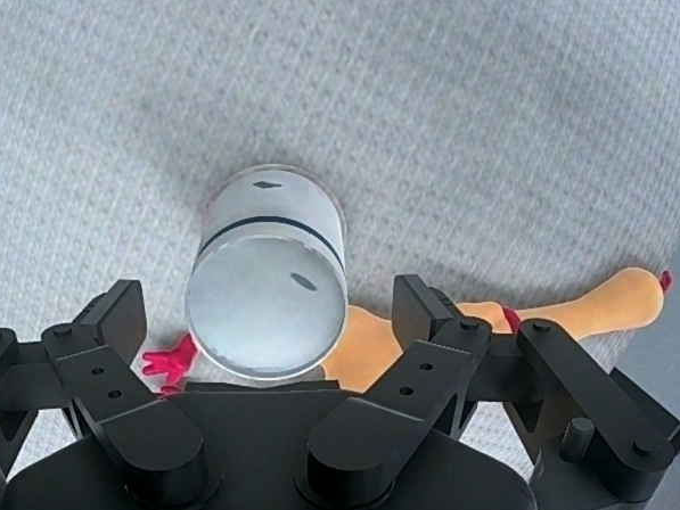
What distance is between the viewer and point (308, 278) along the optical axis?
0.137 m

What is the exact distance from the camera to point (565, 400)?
0.078 metres

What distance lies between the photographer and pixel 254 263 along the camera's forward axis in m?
0.133

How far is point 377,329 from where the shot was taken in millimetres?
212

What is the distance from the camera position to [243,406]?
0.252 ft

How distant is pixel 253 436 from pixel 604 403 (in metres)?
0.065

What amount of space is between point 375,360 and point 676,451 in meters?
0.408

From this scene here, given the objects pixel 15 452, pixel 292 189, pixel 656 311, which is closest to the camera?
pixel 15 452

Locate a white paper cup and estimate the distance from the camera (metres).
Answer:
(281,240), 0.132 metres

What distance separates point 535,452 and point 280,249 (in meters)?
0.091

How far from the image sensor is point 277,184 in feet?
0.588

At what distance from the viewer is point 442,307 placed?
0.119 m

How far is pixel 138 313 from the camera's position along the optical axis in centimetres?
13.2

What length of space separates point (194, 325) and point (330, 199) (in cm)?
10.0

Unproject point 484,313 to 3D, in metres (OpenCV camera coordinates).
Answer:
(0.075, 0.032, 0.218)

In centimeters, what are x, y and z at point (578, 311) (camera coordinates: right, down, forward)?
(14.4, 3.8, 23.9)

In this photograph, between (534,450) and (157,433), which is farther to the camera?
(534,450)

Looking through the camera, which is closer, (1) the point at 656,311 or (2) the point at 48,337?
(2) the point at 48,337
